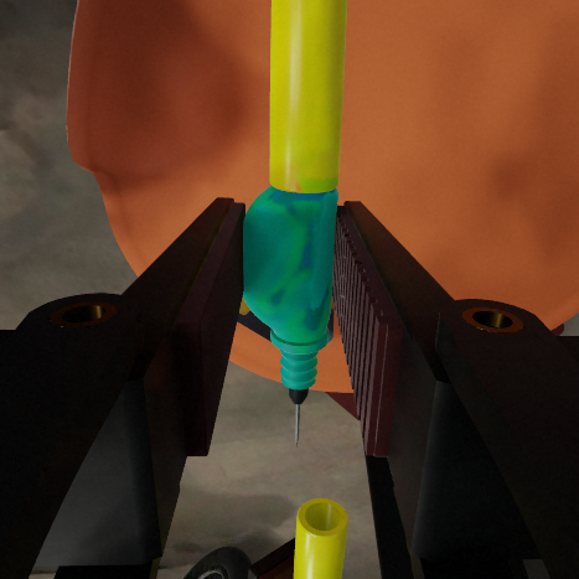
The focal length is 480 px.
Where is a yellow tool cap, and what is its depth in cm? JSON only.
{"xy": [327, 533], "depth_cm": 14.8}
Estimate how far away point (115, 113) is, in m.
0.216
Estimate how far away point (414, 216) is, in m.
0.244
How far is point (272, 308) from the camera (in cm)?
12.1
